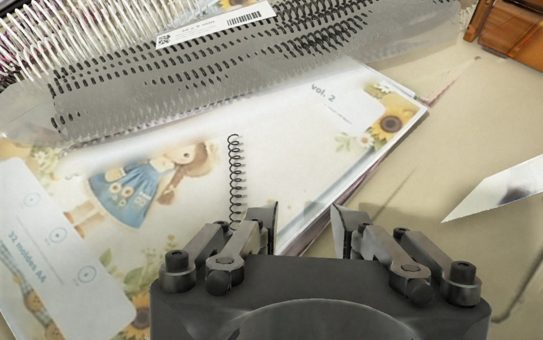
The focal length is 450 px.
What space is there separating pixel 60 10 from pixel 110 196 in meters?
0.24

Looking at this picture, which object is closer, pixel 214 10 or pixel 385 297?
pixel 385 297

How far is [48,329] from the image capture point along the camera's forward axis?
0.25 meters

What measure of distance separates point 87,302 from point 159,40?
0.19 m

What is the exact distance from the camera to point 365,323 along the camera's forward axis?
87 mm

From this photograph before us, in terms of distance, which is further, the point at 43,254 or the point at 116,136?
the point at 116,136

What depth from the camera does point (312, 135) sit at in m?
0.32

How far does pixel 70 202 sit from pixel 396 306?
9.64 inches

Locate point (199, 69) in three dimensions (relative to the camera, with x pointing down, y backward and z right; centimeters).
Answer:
(-7.5, -33.1, -5.3)

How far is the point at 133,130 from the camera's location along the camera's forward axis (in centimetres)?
32.6

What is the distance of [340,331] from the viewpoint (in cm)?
8.2

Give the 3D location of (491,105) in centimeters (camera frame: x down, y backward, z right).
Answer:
(-5.0, -34.8, 17.2)

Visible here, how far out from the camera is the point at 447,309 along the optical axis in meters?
0.12

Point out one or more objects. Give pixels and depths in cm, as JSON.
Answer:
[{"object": "black coil", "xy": [239, 187], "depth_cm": 28.9}, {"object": "white strip", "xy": [480, 198], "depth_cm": 27.2}]

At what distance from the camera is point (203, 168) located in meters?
0.31

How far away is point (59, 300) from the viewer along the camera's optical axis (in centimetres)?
26.1

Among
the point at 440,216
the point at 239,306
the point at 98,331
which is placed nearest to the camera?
the point at 239,306

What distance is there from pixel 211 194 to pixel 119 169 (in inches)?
2.71
